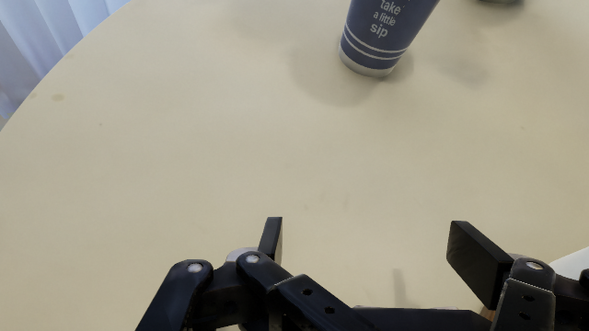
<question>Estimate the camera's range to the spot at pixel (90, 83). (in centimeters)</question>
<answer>26.0 cm.</answer>
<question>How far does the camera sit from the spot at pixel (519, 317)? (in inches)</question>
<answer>3.1 in.</answer>
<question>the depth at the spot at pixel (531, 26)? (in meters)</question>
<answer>0.448 m.</answer>
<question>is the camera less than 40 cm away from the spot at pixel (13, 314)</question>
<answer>Yes.</answer>
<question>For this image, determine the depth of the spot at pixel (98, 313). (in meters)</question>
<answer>0.180 m.</answer>
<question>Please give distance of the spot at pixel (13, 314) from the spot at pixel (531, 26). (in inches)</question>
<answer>24.3 in.</answer>
